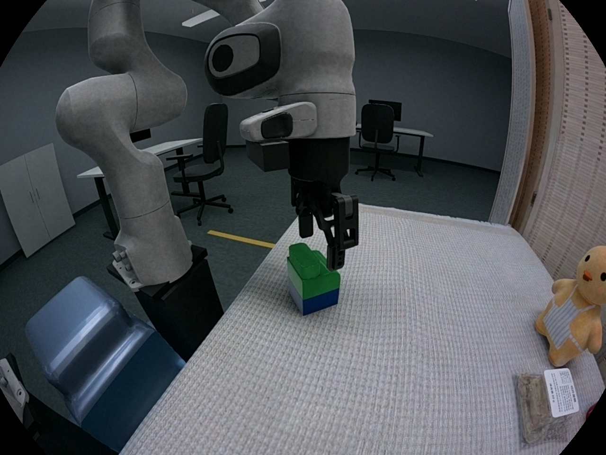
In this picture, how far from the camera is the yellow plush toy at x=548, y=323, in cm? Answer in JSON.

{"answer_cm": 21.7}

I'd like to know the distance between the green block at x=311, y=285 and the dark blue box at x=317, y=304. Measure in cm. Answer in JSON.

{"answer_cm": 4.8}

What depth would a depth sensor at the camera report for the dark blue box at x=317, y=304, in cm? Answer in JSON.

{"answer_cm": 35.2}

Work out how far the clear bag at x=520, y=382 is from the camera's viewpoint. Measure in cm. Answer in JSON.

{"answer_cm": 17.6}

